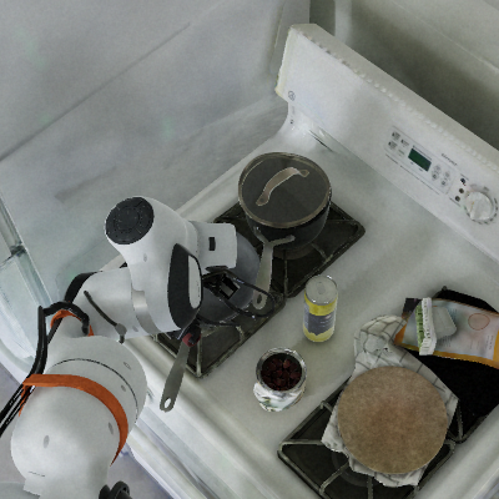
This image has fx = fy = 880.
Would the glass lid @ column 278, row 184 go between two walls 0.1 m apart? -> no
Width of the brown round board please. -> about 0.18 m
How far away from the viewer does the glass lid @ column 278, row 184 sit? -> about 1.52 m
